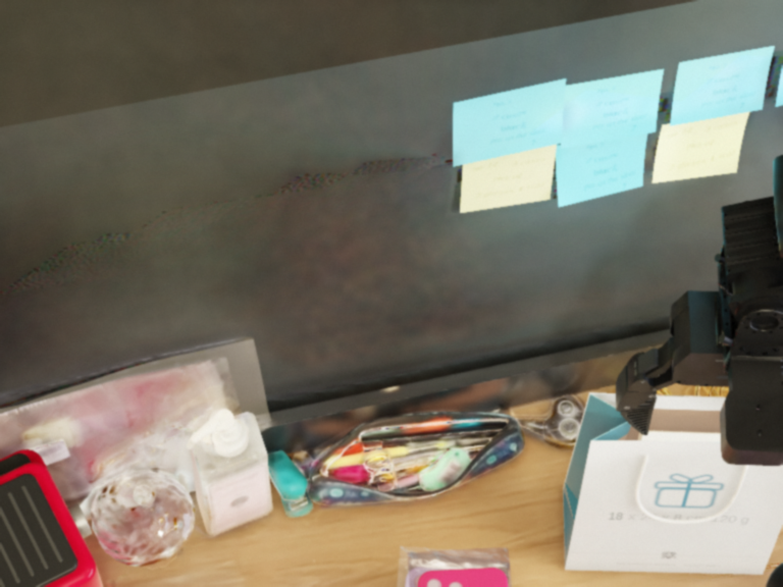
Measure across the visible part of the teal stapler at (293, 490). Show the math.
True span ≈ 6.5 cm
Opposite edges: (277, 451), (304, 515)
Apparent span = √((304 − 277)² + (515 − 451)²) = 69 px
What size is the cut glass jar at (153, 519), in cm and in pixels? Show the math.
True span ≈ 9.2 cm
Opposite edges: (91, 519), (194, 519)
Apparent span = 194 − 91 = 103 px
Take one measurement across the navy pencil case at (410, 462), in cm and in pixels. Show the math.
True span ≈ 8.2 cm
Opposite edges: (403, 413), (416, 499)
Apparent span = √((416 − 403)² + (499 − 413)²) = 87 px
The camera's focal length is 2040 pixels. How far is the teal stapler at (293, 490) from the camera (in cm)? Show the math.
Depth = focal length × true span / apparent span = 2040 × 6.5 / 69 = 192.2 cm
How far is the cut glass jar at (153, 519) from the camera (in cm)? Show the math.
Depth = focal length × true span / apparent span = 2040 × 9.2 / 103 = 182.2 cm
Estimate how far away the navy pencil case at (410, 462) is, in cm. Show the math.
Depth = focal length × true span / apparent span = 2040 × 8.2 / 87 = 192.3 cm
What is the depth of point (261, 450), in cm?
178.2
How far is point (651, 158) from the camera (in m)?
1.68
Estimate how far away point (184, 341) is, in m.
1.77
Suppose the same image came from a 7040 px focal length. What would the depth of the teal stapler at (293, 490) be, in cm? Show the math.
Depth = focal length × true span / apparent span = 7040 × 6.5 / 69 = 663.2 cm
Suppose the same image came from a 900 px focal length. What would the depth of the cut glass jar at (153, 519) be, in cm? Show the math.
Depth = focal length × true span / apparent span = 900 × 9.2 / 103 = 80.4 cm
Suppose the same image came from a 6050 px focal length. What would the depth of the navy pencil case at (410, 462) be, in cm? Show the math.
Depth = focal length × true span / apparent span = 6050 × 8.2 / 87 = 570.2 cm
